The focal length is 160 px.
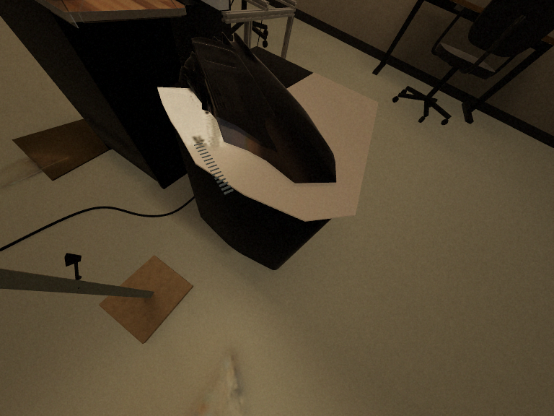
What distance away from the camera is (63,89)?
537 mm

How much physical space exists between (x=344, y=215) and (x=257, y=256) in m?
0.428

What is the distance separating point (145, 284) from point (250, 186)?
1.853ft

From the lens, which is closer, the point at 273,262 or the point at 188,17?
the point at 273,262

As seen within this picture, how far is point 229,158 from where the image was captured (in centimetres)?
25.3

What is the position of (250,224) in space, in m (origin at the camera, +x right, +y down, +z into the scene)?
(-0.070, 0.043, 0.435)

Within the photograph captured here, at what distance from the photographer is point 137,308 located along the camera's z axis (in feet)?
1.642

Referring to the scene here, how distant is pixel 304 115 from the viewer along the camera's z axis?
0.316 meters

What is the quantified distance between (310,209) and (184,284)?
547 millimetres

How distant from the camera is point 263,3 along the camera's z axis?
0.560m

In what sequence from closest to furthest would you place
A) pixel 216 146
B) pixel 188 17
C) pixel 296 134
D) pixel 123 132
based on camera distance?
1. pixel 216 146
2. pixel 296 134
3. pixel 123 132
4. pixel 188 17

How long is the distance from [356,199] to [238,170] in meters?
0.194

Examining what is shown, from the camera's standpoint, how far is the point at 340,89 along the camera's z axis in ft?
1.565

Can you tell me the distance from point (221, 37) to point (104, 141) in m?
0.739

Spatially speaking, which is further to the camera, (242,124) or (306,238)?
(306,238)

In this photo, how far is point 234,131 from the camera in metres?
0.267

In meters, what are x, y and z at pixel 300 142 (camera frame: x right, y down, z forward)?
(0.039, -0.109, 0.274)

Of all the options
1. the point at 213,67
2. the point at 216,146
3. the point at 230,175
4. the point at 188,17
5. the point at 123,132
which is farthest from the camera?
the point at 188,17

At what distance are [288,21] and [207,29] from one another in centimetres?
36.7

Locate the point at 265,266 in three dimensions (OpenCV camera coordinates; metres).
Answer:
(-0.048, 0.233, 0.658)

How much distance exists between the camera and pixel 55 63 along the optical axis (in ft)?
1.426

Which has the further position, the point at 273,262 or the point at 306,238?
the point at 273,262

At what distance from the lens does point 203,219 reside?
698 millimetres
